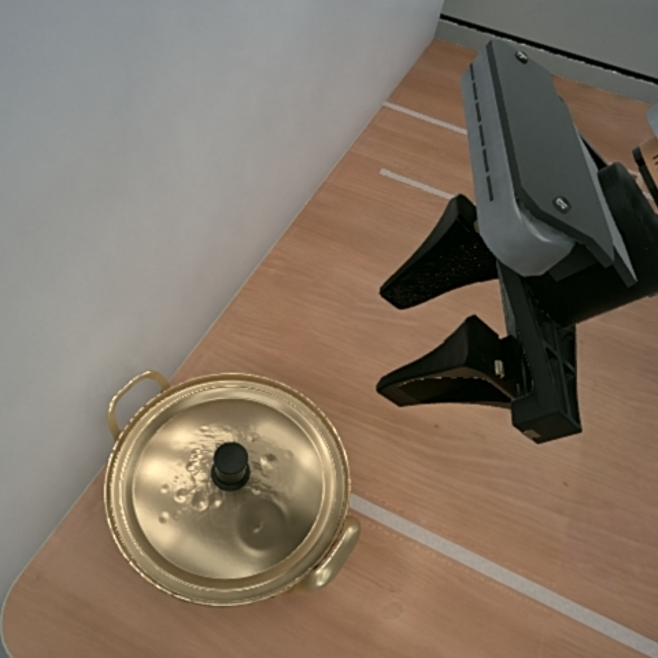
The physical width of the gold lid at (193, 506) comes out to seventeen centimetres.
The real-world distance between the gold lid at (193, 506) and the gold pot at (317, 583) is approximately nine centimetres.
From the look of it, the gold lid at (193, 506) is thirty-seven centimetres from the camera.
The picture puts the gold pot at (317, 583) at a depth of thirty-four centimetres.
